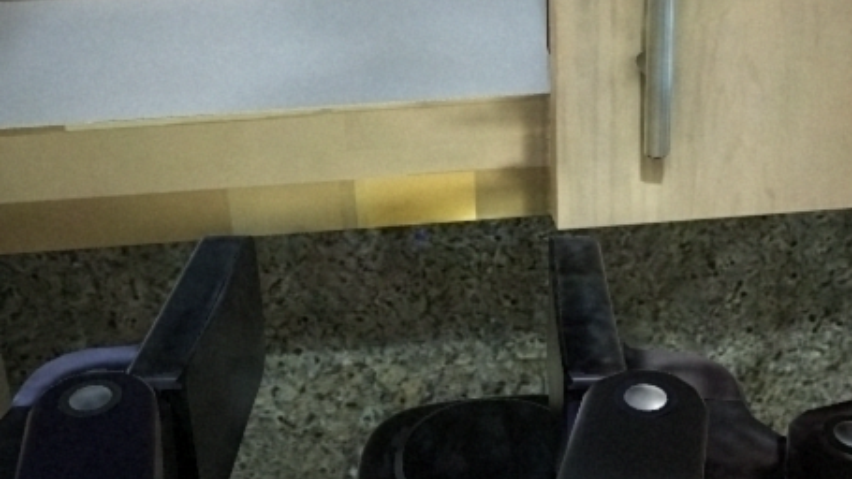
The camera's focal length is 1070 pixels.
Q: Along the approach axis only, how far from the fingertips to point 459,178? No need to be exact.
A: Roughly 37 centimeters.
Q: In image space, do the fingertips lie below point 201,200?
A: Yes.
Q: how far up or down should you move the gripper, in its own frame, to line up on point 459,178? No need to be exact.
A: Down 14 centimeters.
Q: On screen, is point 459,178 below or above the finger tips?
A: Above.
